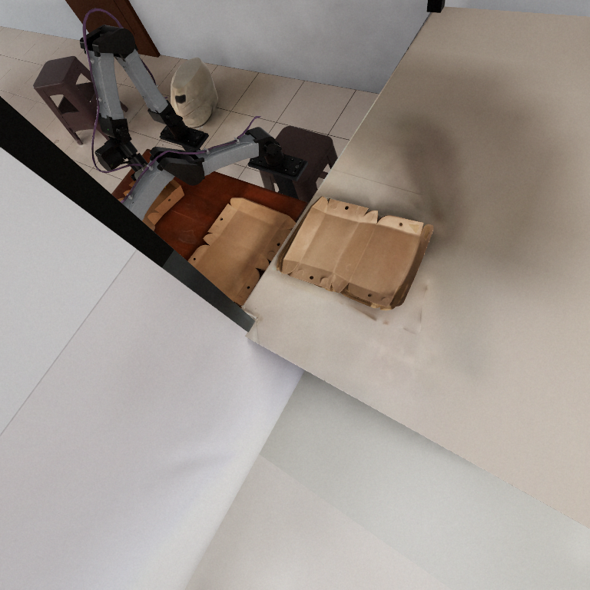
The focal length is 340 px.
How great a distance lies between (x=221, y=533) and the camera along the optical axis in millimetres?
1459

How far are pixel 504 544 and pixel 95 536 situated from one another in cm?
133.5

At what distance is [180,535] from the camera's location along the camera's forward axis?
1.149 meters

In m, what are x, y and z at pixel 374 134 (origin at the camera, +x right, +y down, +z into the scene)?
(0.261, -0.525, 1.125)

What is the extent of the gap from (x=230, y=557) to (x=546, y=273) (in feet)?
5.091

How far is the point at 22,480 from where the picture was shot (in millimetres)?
524

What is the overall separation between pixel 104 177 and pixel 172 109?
1583 mm

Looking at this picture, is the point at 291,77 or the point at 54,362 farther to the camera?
the point at 291,77

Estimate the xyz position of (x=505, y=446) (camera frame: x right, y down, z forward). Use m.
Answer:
(0.445, 0.321, 0.726)

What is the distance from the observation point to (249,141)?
1054 millimetres

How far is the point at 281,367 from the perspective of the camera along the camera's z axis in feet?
4.380

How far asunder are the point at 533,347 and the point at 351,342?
0.412m

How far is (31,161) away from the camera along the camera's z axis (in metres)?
0.365

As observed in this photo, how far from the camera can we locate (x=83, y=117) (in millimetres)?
2496

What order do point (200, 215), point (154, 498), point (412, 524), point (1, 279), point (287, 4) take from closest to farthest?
point (1, 279), point (154, 498), point (200, 215), point (412, 524), point (287, 4)

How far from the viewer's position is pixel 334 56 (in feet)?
6.969

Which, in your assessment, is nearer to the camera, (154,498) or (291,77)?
(154,498)

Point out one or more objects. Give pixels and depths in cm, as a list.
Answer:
- plastic stool [84, 114]: 246.1 cm
